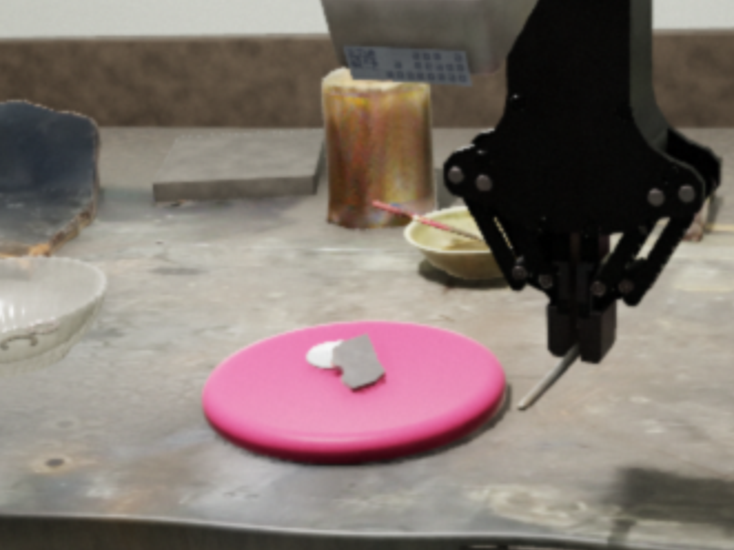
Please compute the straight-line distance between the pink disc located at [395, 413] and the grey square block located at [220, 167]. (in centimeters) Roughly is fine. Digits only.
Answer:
36
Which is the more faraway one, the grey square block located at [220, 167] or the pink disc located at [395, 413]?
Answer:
grey square block
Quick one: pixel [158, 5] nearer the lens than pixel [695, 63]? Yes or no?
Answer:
No
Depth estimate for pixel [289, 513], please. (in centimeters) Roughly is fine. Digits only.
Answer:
56
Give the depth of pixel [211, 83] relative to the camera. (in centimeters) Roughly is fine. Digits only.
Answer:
106
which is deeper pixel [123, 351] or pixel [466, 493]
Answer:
pixel [123, 351]
